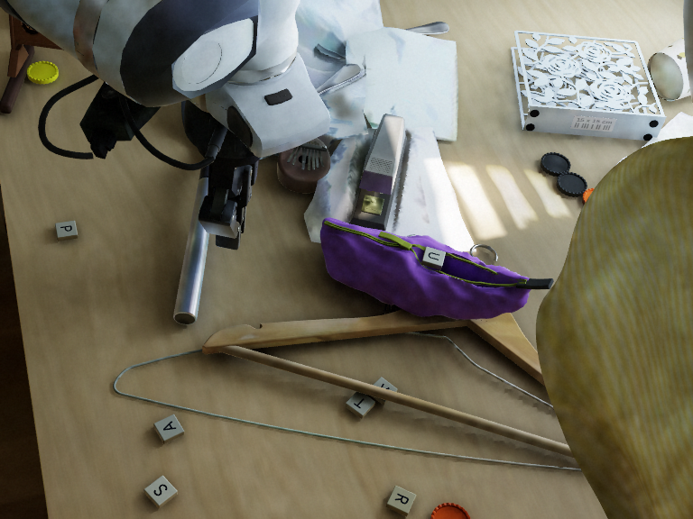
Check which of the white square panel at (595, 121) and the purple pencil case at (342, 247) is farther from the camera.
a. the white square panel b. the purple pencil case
a
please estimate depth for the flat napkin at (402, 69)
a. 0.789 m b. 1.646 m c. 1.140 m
c
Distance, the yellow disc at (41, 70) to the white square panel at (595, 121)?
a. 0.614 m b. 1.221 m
a
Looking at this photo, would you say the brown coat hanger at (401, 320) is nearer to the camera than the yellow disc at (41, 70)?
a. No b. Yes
b
